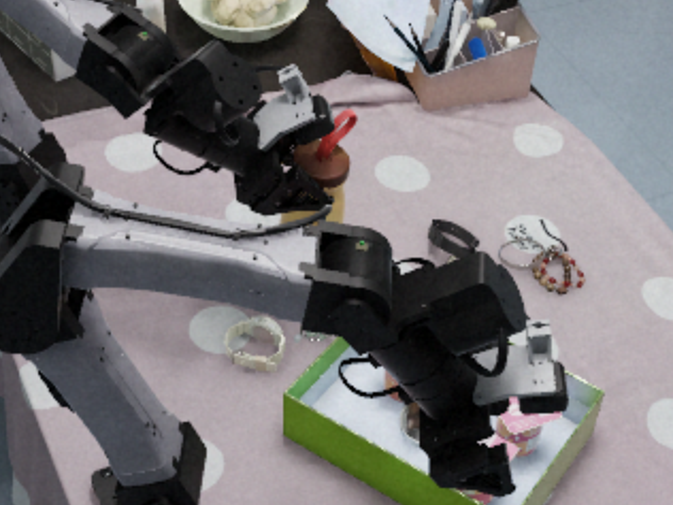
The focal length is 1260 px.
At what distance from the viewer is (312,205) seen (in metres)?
1.348

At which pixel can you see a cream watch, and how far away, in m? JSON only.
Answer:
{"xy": [271, 333], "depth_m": 1.432}

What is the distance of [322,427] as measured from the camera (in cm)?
130.1

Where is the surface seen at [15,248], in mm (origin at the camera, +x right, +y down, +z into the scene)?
(-229, -3, 934)

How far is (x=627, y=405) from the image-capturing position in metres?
1.399

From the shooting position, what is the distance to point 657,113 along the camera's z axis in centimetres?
249.2

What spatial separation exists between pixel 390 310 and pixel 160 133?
0.403m

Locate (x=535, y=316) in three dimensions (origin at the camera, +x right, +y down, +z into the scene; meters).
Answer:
(0.239, 0.077, 1.493)

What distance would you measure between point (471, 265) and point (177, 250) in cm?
22.2

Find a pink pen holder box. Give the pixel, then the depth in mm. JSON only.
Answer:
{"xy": [499, 75], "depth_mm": 1752}

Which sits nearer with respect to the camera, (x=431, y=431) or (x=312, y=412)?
(x=431, y=431)

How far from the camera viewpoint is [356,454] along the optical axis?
1293mm

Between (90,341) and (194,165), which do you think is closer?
(90,341)

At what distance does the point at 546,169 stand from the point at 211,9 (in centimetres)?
55.0

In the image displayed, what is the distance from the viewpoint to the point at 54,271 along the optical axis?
36.41 inches

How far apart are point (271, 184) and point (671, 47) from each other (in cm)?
161.5

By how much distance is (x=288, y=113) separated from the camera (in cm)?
128.2

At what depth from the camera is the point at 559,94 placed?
252.2 centimetres
